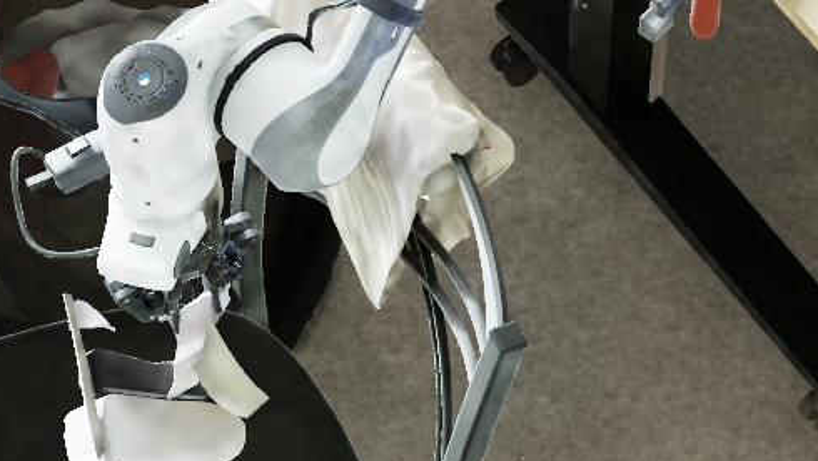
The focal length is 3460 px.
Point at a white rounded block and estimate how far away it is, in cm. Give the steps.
Position in the image: (177, 430)
Edges: (81, 390), (256, 386)
Apparent span = √((256 − 81)² + (390 − 386)²) = 175 px
Real span ≈ 15.2 cm
Distance from the camera = focal length × real span / apparent span = 3460 × 15.2 / 175 = 300.5 cm
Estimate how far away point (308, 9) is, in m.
2.98
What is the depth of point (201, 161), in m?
2.74
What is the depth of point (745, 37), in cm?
401.3
